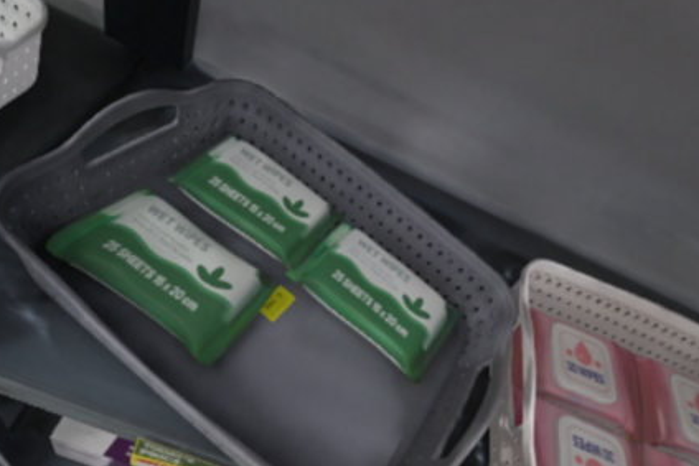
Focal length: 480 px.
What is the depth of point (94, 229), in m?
0.353
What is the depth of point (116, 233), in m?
0.353
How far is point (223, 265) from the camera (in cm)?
37.0
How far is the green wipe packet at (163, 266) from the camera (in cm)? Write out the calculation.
Actual size ≈ 14.8 cm
Edges: (90, 213), (245, 327)
Apparent size = √((245 - 90)² + (327 - 213)²) = 192 px
Distance from the camera = focal length · actual size / apparent size = 480 · 14.8 / 192 = 37.0 cm
